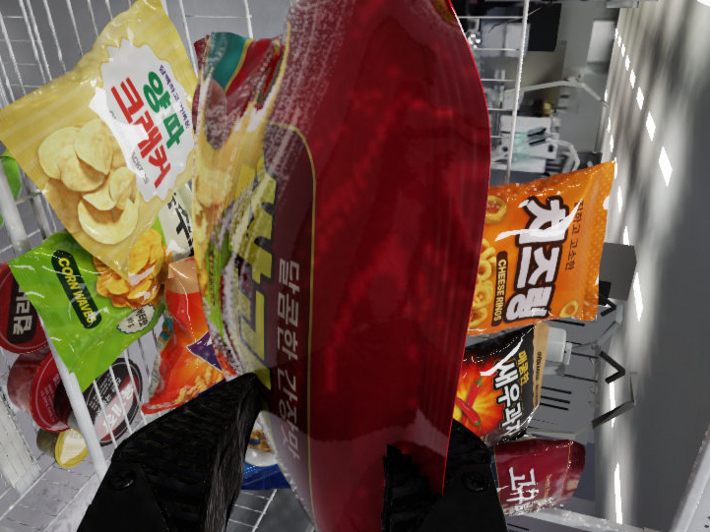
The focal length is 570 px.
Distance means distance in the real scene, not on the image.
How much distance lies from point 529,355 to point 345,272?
0.56m

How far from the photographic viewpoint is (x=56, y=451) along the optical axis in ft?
2.71

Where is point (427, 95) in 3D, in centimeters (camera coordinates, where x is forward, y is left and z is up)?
(9.8, -1.2, 2.9)

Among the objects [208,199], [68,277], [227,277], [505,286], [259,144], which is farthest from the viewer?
[505,286]

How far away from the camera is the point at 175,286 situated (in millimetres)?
549

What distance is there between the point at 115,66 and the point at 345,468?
0.44m

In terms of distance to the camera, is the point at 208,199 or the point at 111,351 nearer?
the point at 208,199

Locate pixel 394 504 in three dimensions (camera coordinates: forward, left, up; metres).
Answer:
(0.119, -0.008, -0.050)

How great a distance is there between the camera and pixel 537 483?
26.95 inches

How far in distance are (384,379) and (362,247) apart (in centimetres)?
3.0

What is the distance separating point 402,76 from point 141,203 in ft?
1.48

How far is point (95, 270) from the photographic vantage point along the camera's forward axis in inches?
19.01

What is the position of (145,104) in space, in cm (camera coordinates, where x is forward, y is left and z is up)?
(49.9, 18.4, 14.2)

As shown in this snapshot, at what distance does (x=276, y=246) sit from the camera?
5.72 inches

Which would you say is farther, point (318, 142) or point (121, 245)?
point (121, 245)

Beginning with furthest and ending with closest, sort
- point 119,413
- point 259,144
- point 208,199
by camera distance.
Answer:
point 119,413, point 208,199, point 259,144

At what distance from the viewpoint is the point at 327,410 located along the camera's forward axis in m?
0.14

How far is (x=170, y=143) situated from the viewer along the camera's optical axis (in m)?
0.54

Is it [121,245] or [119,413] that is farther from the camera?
[119,413]

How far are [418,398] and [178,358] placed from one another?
1.683 feet

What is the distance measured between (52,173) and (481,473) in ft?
1.36

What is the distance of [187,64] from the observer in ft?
1.85

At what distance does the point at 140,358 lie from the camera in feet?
5.34
